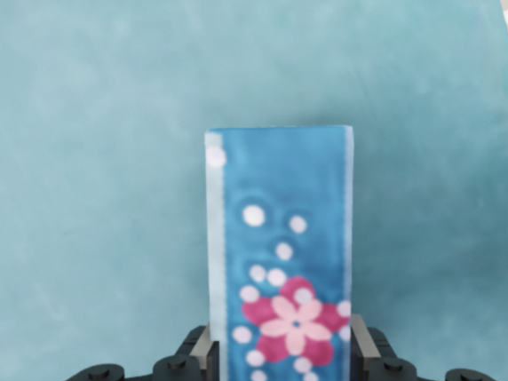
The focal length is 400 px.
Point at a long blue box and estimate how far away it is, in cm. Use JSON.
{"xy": [268, 316], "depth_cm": 12.5}
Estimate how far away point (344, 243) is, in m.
0.12
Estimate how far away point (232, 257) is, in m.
0.12
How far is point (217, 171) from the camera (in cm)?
11.8
